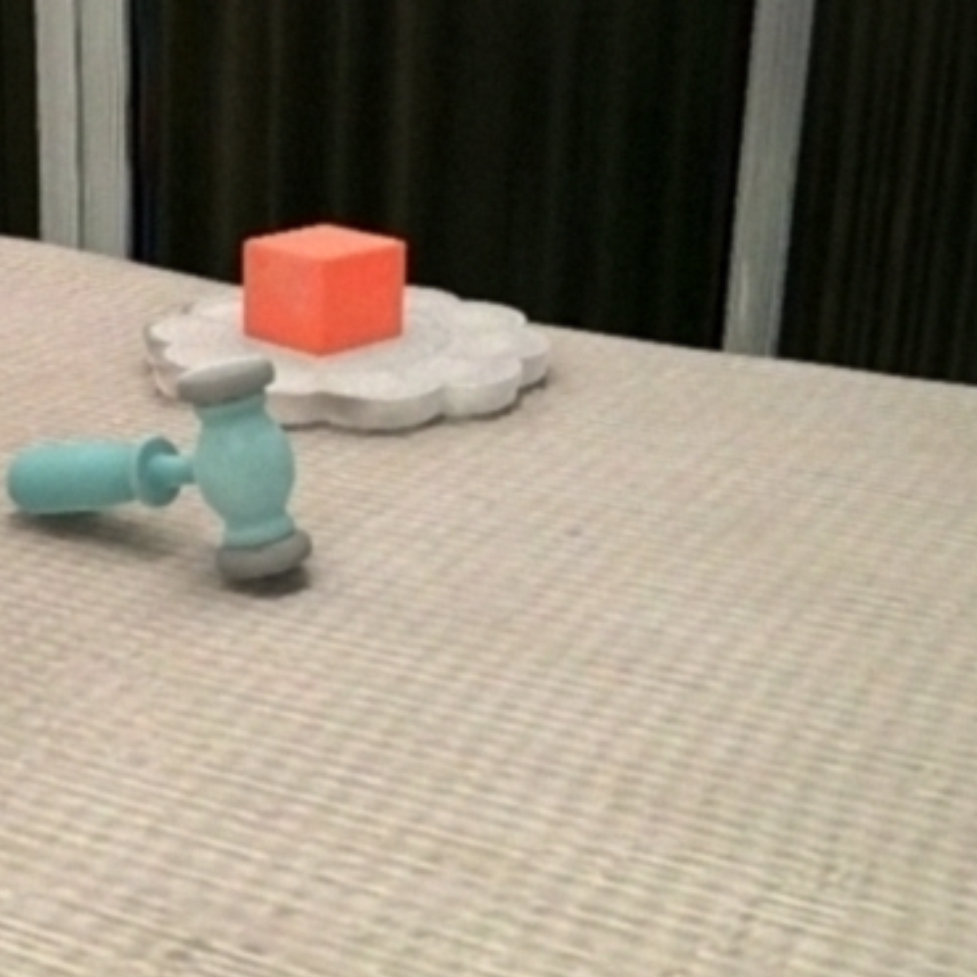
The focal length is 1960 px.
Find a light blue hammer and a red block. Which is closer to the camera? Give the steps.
Light blue hammer: pixel (242, 438), depth ≈ 64.6 cm
Red block: pixel (353, 279), depth ≈ 86.0 cm
Comparison: 64.6 < 86.0
Answer: light blue hammer
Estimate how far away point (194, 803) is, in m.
0.525
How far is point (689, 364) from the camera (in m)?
0.906
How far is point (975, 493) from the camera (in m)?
0.751
